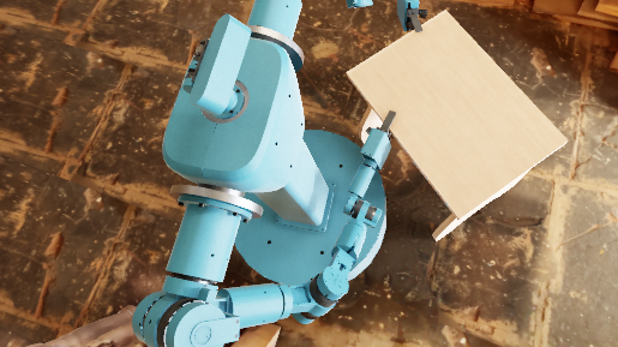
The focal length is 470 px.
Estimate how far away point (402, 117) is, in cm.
141.4
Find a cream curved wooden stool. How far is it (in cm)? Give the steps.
Pixel: (431, 94)
Opposite edges: (392, 43), (503, 193)
Apparent size = √((503 - 392)² + (193 - 43)²) = 187 px
Actual size ≈ 57.8 cm
Depth = focal length × actual size / apparent size = 470 × 57.8 / 187 = 145.3 cm
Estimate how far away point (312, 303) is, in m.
1.08
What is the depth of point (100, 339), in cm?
150.3
